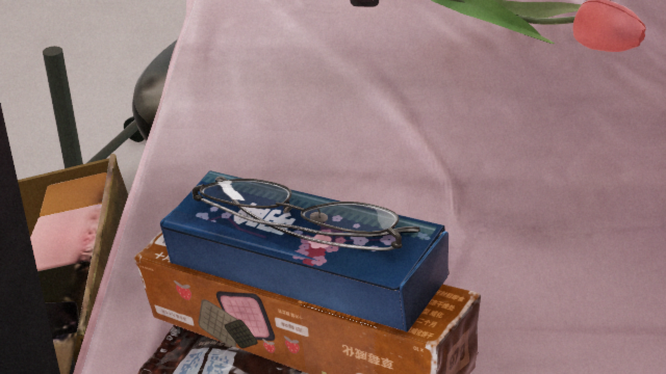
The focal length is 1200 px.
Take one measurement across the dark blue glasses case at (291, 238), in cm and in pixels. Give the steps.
Actual span: about 16.7 cm
Endpoints: (177, 205), (442, 283)
Apparent span = sqrt((442 - 177)^2 + (283 - 205)^2) = 276 px
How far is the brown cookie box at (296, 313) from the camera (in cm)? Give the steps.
Actual span: about 21.3 cm
Endpoints: (143, 285), (477, 347)
Apparent span = sqrt((477 - 143)^2 + (347 - 285)^2) = 340 px
Distance from the camera = focal length * actual span / apparent span = 1200 * 21.3 / 340 = 75.2 cm
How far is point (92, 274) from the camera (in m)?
1.479
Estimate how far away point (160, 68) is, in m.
1.620
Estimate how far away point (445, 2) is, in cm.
89.7
